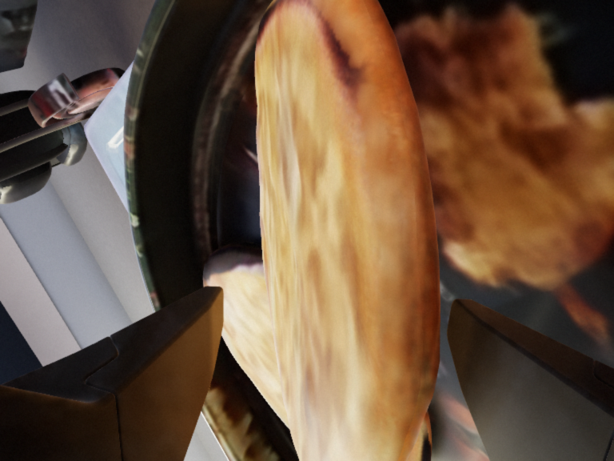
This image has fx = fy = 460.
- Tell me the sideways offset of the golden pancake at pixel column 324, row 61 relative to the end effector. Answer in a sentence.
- Laterally, the golden pancake at pixel column 324, row 61 lies away from the gripper tips by 0.3cm to the left.
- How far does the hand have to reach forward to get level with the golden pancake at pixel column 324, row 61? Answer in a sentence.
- The remaining forward travel before the fingers are even with the golden pancake at pixel column 324, row 61 is 1.4cm.
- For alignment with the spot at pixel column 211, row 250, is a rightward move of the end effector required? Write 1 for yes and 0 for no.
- 0
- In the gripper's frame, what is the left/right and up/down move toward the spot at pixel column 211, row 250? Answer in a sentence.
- To center the spot at pixel column 211, row 250 on the tool axis, the gripper moves 8.0cm to the left and 7.5cm down.
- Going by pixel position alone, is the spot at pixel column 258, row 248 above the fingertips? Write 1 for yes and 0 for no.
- 1.
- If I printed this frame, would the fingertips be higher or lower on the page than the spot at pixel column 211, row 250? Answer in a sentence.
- In the frame, the fingertips appear lower than the spot at pixel column 211, row 250.
